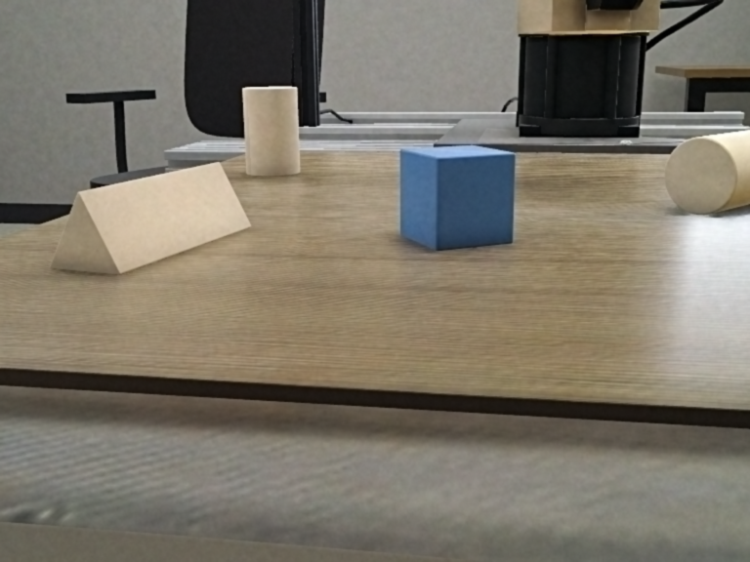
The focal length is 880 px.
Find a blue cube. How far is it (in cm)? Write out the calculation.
Pixel: (453, 212)
Opposite edges: (400, 198), (514, 198)
Span in the image = 514 - 400 = 114 px
Real span ~ 4.0 cm
Depth = focal length * real span / span in the image = 880 * 4.0 / 114 = 30.9 cm
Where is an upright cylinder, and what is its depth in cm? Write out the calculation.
Pixel: (270, 142)
Opposite edges: (269, 86), (272, 176)
Span in the image = sqrt((272 - 269)**2 + (176 - 86)**2) = 90 px
Real span ~ 4.7 cm
Depth = focal length * real span / span in the image = 880 * 4.7 / 90 = 46.0 cm
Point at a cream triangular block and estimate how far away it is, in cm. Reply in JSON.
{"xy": [91, 238], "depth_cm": 26.2}
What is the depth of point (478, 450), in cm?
15.0
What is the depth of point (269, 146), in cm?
46.6
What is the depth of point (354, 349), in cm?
19.3
